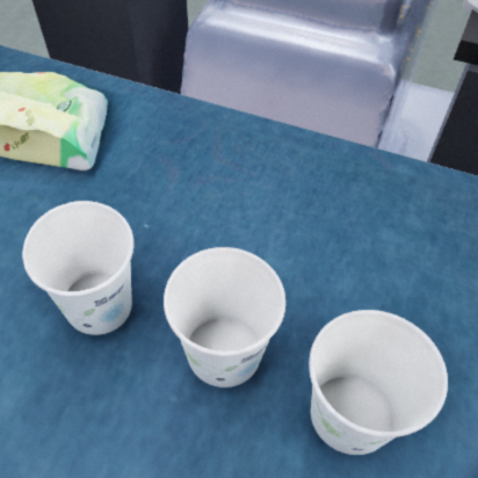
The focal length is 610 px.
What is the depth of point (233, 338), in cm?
42.9
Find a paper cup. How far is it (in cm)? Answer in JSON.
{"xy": [398, 369], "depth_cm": 37.1}
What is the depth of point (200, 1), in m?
1.844
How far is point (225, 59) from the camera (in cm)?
71.4
